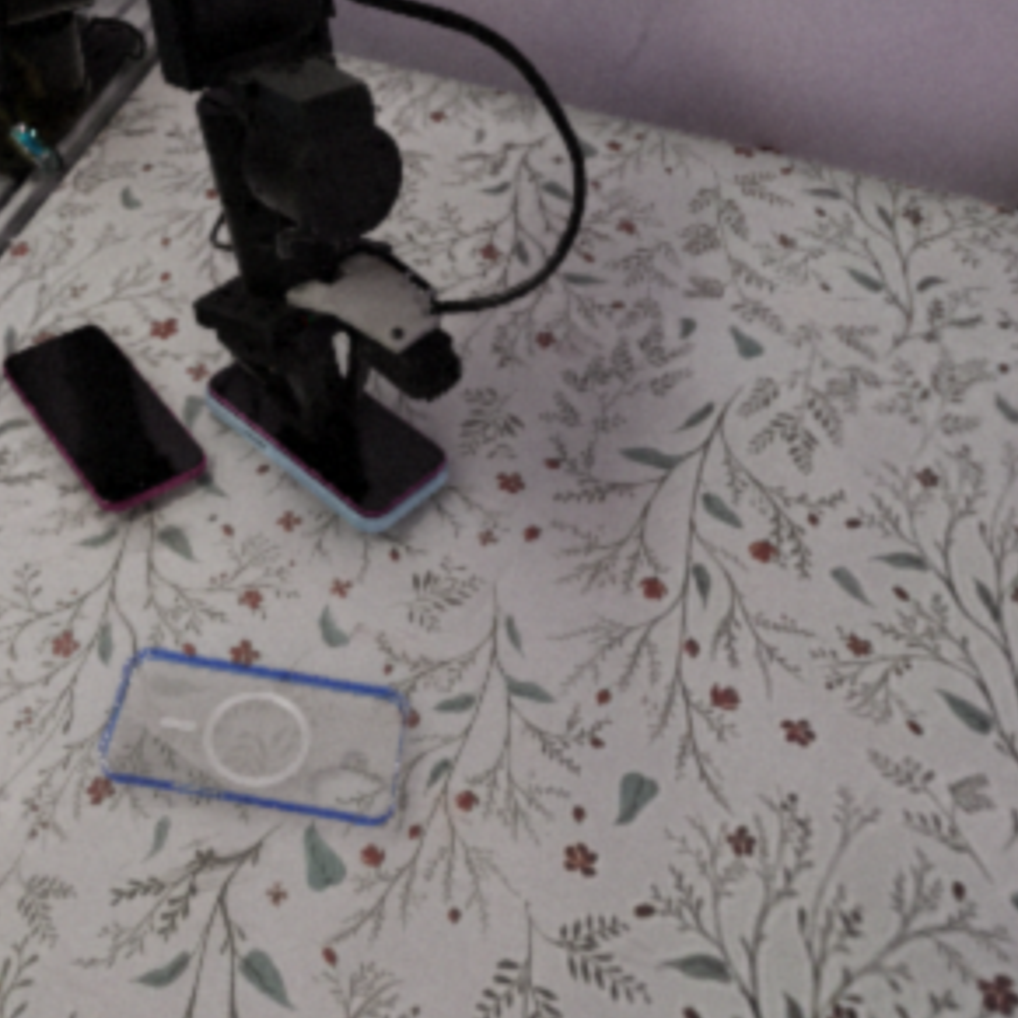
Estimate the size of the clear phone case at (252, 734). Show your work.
True span ≈ 15.0 cm
Opposite edges: (111, 710), (401, 760)
Span in pixels = sqrt((401 - 111)^2 + (760 - 710)^2) = 294 px
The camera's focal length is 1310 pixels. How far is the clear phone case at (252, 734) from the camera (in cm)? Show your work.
Depth = focal length * true span / span in pixels = 1310 * 15.0 / 294 = 66.8 cm
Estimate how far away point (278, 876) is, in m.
0.623
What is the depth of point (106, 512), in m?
0.761
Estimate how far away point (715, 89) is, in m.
1.065
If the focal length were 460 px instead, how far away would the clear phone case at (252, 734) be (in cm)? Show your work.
Depth = focal length * true span / span in pixels = 460 * 15.0 / 294 = 23.5 cm
